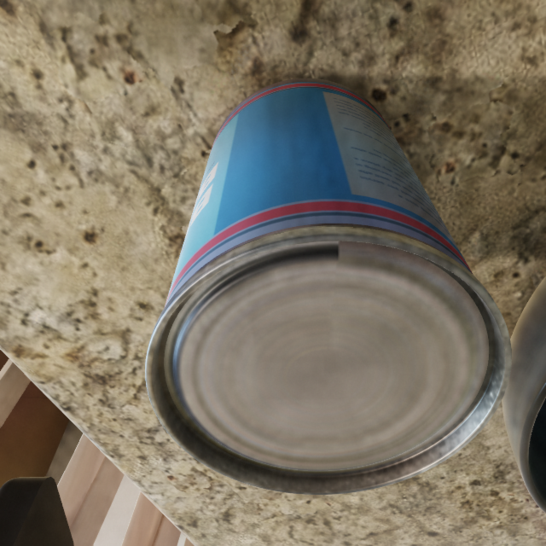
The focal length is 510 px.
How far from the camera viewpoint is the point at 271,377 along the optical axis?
108 millimetres

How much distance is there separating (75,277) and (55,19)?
10.6 cm

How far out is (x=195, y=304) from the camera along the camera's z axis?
3.81 inches

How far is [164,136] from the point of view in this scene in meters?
0.191

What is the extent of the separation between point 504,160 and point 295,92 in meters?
0.090

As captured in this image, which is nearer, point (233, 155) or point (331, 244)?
point (331, 244)

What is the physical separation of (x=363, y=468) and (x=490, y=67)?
0.141 m

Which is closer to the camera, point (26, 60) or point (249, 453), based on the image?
point (249, 453)

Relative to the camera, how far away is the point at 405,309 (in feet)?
0.317

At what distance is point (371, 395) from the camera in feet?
0.363

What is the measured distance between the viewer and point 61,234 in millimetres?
215

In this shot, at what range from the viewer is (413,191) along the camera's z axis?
114 millimetres

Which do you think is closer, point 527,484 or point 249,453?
point 249,453

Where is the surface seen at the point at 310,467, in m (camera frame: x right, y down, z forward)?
(0.009, 0.047, 0.123)

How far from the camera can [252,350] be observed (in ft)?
0.339

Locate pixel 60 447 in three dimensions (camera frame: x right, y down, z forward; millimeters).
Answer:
(-609, 499, 1448)

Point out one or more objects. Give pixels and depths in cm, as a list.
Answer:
- blue can (308,312): 9.8 cm
